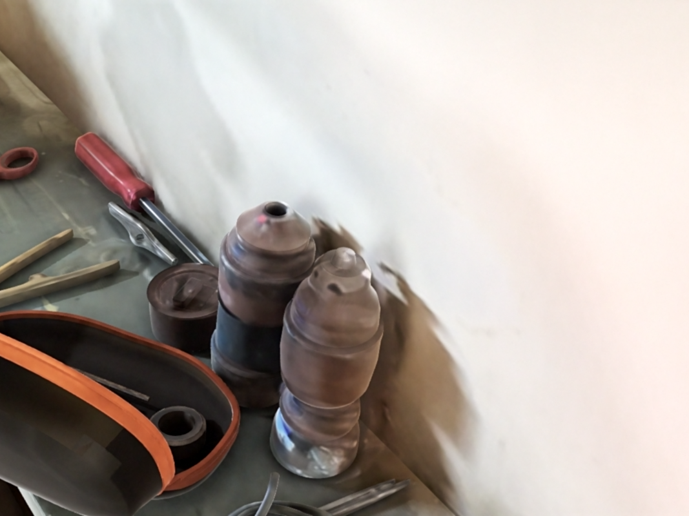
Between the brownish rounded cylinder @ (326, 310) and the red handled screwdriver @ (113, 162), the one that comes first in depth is the brownish rounded cylinder.
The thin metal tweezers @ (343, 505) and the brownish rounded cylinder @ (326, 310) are 11.5 cm apart.
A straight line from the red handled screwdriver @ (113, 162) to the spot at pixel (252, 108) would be 21.5 cm long.
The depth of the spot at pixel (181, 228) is 66.4 cm.
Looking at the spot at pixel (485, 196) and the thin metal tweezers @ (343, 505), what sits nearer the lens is the spot at pixel (485, 196).
